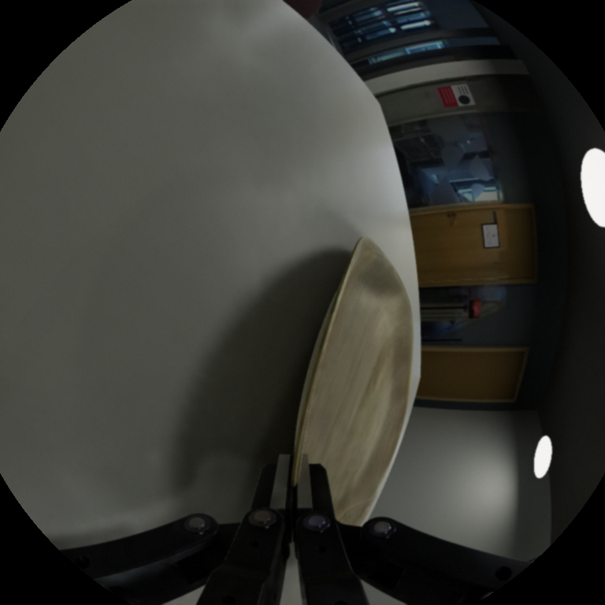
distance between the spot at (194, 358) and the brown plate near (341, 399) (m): 0.117
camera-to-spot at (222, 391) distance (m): 0.085
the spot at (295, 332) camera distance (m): 0.124
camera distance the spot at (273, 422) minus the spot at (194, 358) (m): 0.032
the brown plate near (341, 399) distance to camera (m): 0.160
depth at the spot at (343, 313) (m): 0.161
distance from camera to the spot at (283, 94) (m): 0.118
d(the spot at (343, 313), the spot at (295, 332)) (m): 0.050
